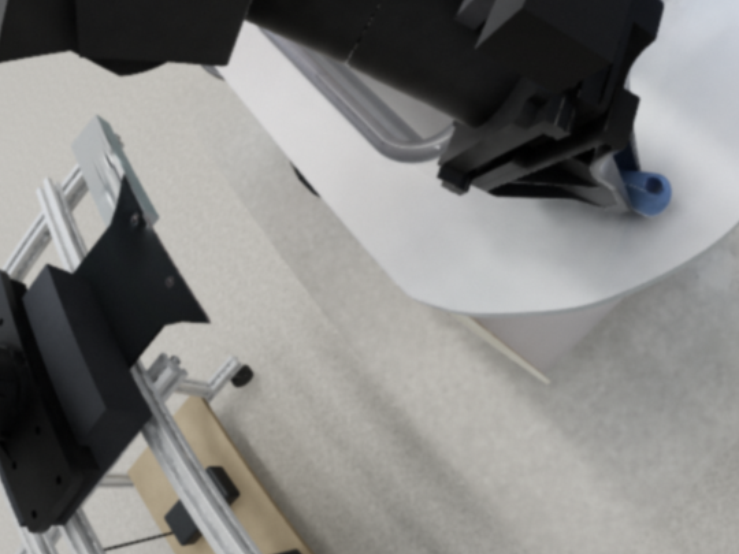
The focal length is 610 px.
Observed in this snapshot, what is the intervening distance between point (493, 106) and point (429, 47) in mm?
32

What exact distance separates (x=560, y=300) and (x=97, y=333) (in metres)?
0.34

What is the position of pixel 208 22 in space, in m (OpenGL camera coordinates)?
(-0.051, 0.074, -0.170)

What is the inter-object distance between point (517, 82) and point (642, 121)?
144 millimetres

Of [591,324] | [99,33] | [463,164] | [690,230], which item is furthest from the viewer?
[591,324]

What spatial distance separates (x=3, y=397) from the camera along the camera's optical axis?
14.45 inches

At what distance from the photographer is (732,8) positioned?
301 mm

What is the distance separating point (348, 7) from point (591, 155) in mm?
106

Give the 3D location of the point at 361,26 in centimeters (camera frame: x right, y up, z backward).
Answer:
(-0.6, 8.3, -19.5)

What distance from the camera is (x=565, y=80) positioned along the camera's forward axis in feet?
0.46

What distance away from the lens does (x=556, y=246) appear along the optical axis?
0.31 metres

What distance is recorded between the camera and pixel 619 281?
0.29m

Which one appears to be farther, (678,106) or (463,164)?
(678,106)

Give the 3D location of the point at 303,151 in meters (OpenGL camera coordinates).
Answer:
(-0.045, 0.081, -0.392)

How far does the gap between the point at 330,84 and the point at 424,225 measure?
0.12 metres

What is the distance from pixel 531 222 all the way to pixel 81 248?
0.41 metres

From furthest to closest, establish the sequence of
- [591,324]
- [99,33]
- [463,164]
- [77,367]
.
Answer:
1. [591,324]
2. [77,367]
3. [463,164]
4. [99,33]

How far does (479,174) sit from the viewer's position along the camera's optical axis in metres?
0.26

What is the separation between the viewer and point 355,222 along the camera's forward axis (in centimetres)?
36.1

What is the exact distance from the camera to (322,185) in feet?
1.24

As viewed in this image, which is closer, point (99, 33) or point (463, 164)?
point (99, 33)

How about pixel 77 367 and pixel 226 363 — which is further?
pixel 226 363

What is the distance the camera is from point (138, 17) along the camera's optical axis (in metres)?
0.16
